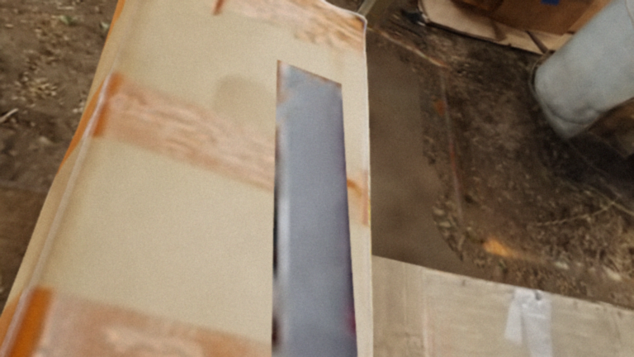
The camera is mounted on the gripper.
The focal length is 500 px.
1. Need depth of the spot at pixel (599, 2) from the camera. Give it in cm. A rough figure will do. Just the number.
102
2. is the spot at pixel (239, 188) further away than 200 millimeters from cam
Yep
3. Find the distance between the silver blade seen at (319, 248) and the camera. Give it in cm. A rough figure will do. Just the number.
12
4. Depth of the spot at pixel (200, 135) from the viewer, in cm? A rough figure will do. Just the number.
29
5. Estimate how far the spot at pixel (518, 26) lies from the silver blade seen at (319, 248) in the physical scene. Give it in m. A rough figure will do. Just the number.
1.31
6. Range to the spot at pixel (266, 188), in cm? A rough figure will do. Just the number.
29
